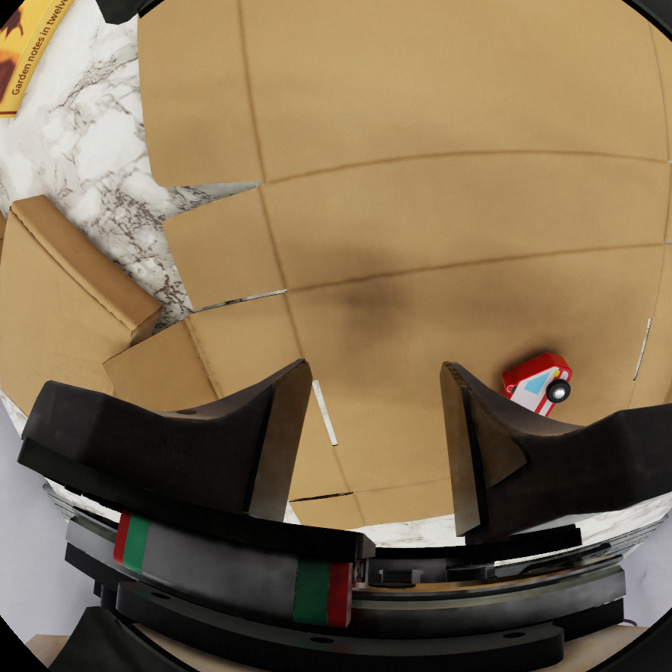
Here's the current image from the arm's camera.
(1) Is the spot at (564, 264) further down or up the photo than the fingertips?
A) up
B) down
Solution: A
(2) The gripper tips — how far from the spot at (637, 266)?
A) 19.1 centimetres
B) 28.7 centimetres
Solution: A
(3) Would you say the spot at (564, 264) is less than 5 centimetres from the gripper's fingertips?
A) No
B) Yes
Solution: A
